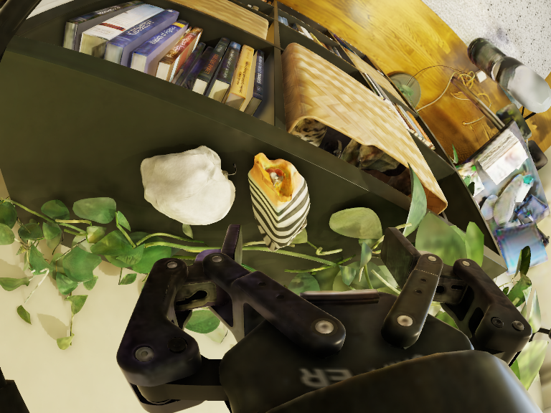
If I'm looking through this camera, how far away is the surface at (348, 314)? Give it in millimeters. 84 mm.
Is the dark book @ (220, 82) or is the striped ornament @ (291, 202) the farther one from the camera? The dark book.
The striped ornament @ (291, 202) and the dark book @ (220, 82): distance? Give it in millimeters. 216 mm.
